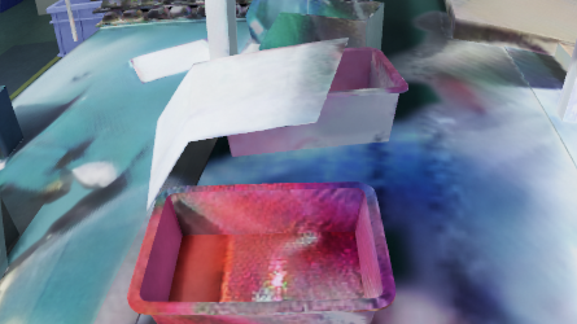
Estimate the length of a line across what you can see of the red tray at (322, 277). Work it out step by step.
True size: about 21.8 cm
Opposite edges: (136, 262), (388, 255)
Size in the image = sqrt((388 - 136)^2 + (262 - 255)^2) = 252 px
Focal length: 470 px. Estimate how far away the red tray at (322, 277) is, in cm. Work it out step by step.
Distance = focal length * true size / size in the image = 470 * 21.8 / 252 = 40.7 cm
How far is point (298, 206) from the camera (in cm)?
47.7
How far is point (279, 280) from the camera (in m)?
0.45
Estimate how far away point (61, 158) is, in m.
0.60
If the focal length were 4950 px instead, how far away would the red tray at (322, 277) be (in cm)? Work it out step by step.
Distance = focal length * true size / size in the image = 4950 * 21.8 / 252 = 428.2 cm
